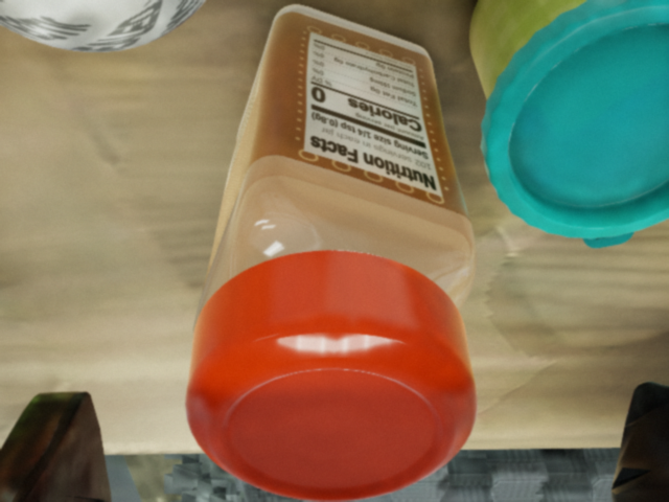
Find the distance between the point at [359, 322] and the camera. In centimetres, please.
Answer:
8.1
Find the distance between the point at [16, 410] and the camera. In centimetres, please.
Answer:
26.7
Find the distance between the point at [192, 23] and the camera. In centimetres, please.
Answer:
16.2
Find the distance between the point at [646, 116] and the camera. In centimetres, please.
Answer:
12.5
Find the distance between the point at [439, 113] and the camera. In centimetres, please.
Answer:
14.1
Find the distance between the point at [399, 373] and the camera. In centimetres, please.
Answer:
8.3
